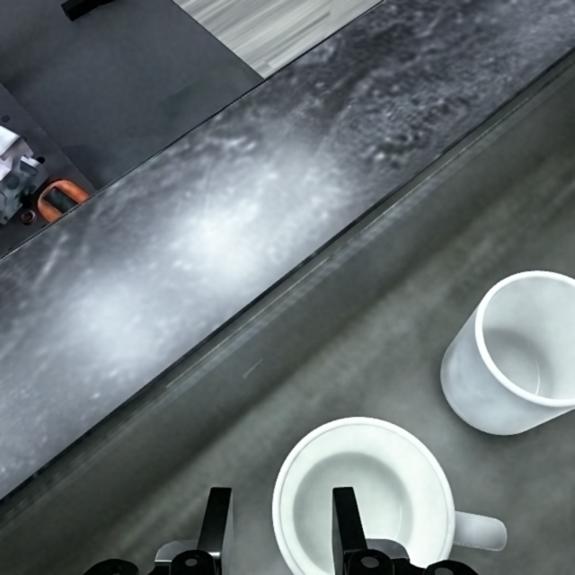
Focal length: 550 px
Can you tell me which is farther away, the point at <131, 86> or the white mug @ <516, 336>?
The point at <131, 86> is further.
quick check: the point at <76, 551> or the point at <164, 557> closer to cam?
It looks like the point at <164, 557> is nearer.
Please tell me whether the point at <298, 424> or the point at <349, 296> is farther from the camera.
The point at <298, 424> is the farther one.
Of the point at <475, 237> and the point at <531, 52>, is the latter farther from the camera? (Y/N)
N
